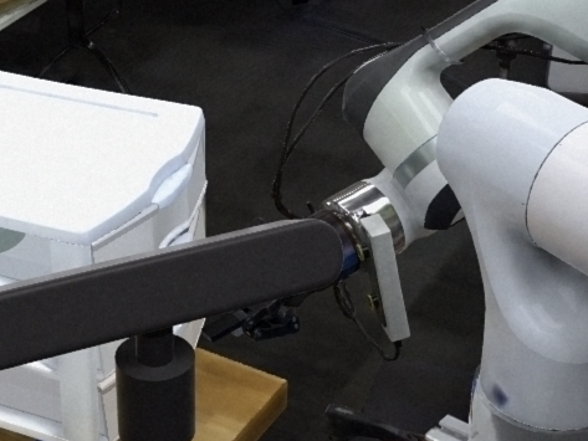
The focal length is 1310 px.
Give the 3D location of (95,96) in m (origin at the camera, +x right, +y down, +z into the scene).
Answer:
(-0.210, -0.131, 1.368)

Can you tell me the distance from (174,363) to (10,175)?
2.355 feet

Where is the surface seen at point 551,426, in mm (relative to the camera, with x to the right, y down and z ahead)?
(202, 163, 1066)

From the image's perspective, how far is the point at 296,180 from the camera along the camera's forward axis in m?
3.309

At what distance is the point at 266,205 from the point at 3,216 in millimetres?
2055

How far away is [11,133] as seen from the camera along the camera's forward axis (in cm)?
129.8

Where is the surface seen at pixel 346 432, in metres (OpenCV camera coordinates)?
(0.052, 0.215, 1.346)

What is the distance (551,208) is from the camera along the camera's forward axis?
0.967 m

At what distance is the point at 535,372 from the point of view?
3.428ft

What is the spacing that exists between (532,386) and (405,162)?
13.43 inches

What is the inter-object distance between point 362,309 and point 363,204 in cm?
147.9

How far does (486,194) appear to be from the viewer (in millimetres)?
1018

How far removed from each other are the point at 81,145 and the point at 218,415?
0.334 m

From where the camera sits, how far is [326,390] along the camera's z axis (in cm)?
259.3

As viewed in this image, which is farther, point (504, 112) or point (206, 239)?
point (504, 112)

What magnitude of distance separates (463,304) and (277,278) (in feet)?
7.678

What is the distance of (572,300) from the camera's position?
1045mm

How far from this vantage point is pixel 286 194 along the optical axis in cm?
324.8

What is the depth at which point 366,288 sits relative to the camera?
290.2 centimetres
